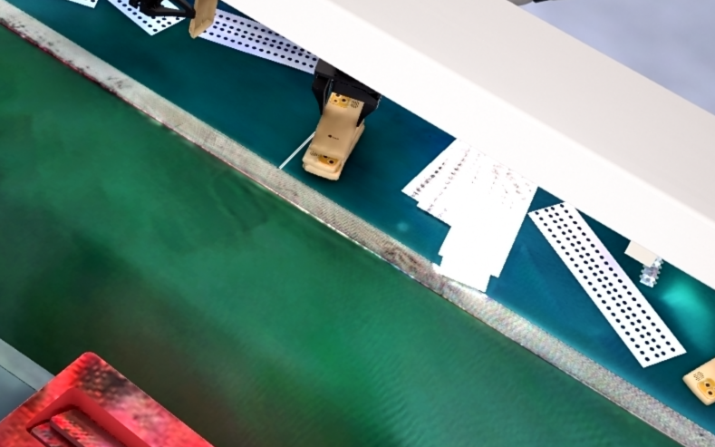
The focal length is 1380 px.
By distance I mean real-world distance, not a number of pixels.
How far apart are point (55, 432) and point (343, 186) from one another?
2.113 feet

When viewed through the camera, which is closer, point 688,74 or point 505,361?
point 505,361

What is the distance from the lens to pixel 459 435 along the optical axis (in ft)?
5.85

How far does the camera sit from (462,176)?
6.838ft

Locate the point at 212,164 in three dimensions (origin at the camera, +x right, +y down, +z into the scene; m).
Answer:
(-0.212, -0.086, 2.013)

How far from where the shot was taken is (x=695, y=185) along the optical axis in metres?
0.70

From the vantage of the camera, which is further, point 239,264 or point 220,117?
point 220,117

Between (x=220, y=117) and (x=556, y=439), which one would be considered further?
(x=220, y=117)

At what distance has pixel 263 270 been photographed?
6.231ft

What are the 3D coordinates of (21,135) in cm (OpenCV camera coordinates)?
(-48.1, -12.6, 197.4)

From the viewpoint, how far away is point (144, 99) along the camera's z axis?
2068 millimetres

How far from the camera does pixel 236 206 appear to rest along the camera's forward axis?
196.8cm

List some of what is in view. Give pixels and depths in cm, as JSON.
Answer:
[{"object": "white strips", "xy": [479, 247], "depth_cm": 200.0}, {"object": "pale conveyor belt rail", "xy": [465, 296], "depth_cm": 193.7}, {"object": "beige phone case", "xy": [197, 25], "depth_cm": 203.6}]

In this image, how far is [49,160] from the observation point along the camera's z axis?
1954 millimetres

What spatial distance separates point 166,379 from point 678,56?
2297mm

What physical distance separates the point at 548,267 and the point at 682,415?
0.953ft

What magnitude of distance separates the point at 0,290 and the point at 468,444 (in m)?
0.64

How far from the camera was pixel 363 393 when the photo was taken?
1797mm
